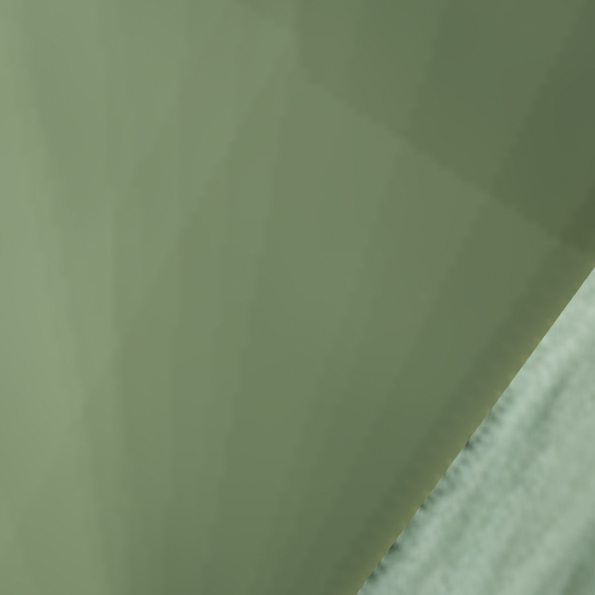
how far away is the spot at pixel x=550, y=573 from the camera in this shot
Give it in feet. Leave out the unit.
4.0
camera to the spot at pixel x=309, y=522 distance pls
Give it in feet. Leave out the unit.
7.0
The spot at pixel x=229, y=276 is how far from the camera? Give it in feet. Leave out the unit.
6.6
From this vantage point, how far off is the spot at pixel x=12, y=20? Give it in feet. Leave out the unit.
6.4
From the camera, how far is the spot at pixel x=195, y=557? Give it in feet. Leave out the unit.
7.2
The spot at pixel x=472, y=418: more than 20 feet from the lens or not? Return a boolean.
False
depth of the spot at pixel x=322, y=351
Give it in feet. Leave out the unit.
6.6
what's the real distance the spot at pixel x=322, y=351 to the spot at pixel x=472, y=418
Give it in feet. Leave out the unit.
0.5
